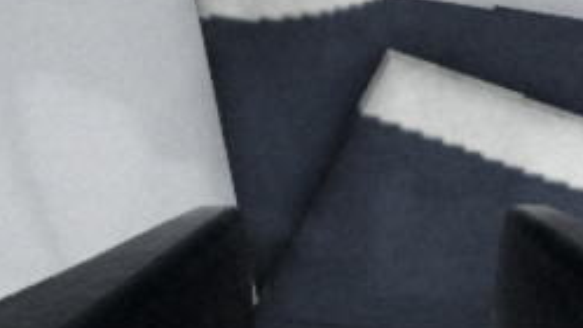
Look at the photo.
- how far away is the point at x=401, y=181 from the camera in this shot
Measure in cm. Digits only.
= 10.5
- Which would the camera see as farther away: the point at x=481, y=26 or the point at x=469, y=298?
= point at x=469, y=298
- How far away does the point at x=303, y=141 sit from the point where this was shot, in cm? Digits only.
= 11.0
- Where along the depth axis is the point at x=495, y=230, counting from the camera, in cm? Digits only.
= 10.6
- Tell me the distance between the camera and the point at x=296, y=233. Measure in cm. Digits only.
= 11.6
